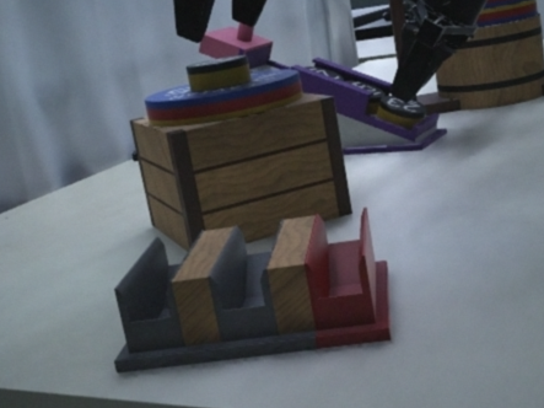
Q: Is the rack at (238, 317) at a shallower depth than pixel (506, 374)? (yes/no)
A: No
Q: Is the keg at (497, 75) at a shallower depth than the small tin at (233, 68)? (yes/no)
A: No
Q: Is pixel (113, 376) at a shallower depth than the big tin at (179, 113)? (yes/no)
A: Yes
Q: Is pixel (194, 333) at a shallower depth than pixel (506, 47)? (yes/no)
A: Yes
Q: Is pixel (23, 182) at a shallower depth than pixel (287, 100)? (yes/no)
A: No
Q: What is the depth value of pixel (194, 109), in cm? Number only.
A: 67.7
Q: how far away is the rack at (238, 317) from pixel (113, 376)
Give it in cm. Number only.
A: 7.6
